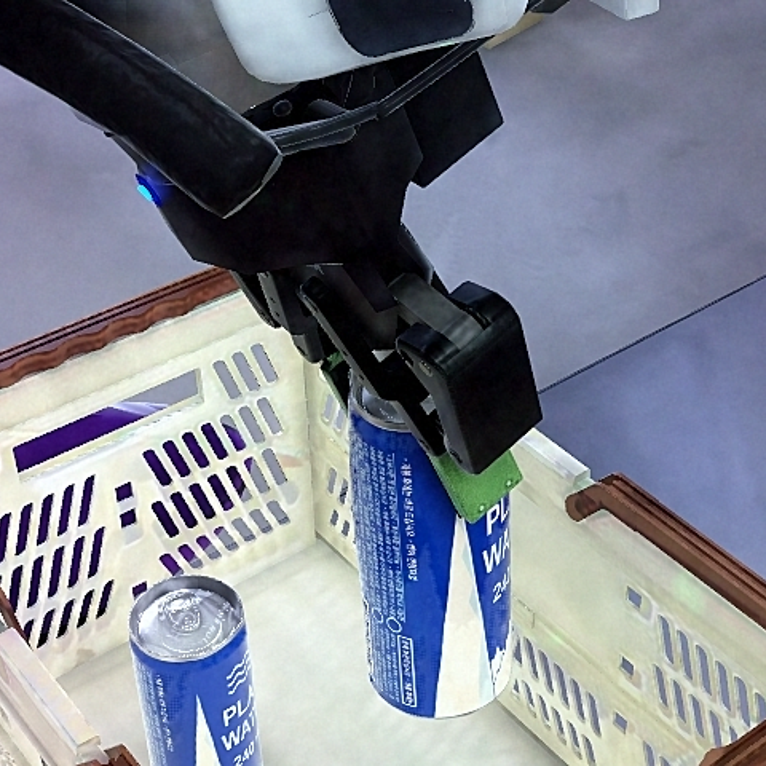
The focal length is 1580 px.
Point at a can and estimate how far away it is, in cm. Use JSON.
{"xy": [203, 710], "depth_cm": 70.1}
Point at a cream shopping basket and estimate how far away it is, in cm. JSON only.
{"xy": [144, 339], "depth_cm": 77.4}
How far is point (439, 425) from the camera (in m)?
0.466
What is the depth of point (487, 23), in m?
0.354
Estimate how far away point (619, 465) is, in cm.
234.9
